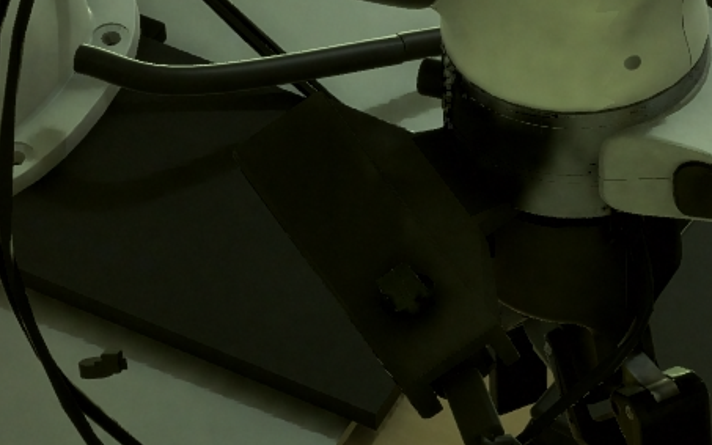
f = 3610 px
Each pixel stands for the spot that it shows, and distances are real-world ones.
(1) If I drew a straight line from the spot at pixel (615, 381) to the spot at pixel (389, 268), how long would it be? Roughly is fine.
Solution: Around 11 cm
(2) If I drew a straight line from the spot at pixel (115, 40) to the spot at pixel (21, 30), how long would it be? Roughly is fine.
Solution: Around 40 cm
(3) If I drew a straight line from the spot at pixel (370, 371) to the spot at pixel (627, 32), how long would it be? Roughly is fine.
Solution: Around 37 cm
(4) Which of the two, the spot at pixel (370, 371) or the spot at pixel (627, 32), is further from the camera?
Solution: The spot at pixel (370, 371)
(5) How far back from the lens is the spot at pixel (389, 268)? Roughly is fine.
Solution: Around 117 cm
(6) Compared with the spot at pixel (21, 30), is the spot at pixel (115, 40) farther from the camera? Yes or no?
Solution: Yes
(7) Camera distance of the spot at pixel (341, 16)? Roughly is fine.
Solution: Around 163 cm
